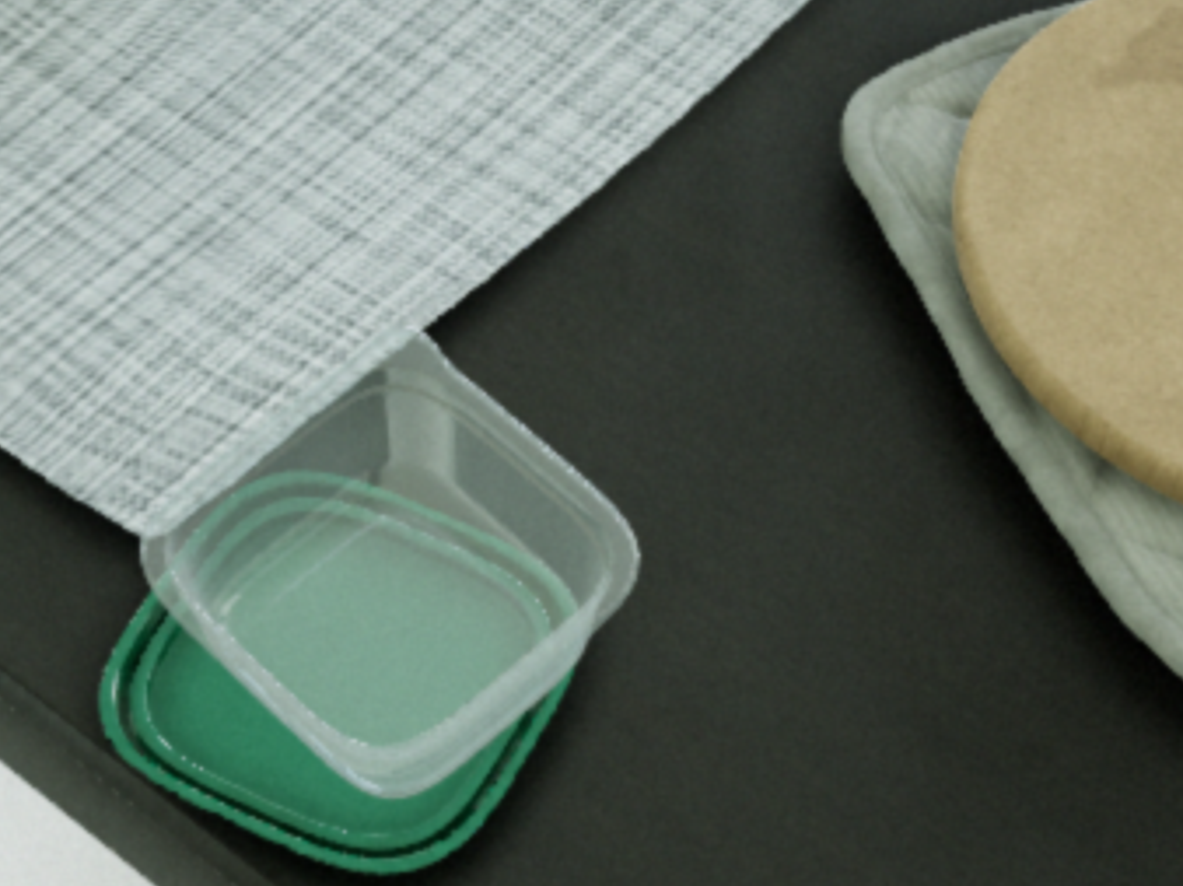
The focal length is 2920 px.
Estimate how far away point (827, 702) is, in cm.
65.4
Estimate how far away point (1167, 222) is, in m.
0.695
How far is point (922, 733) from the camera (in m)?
0.650
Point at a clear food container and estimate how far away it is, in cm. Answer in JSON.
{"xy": [456, 530], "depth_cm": 66.9}
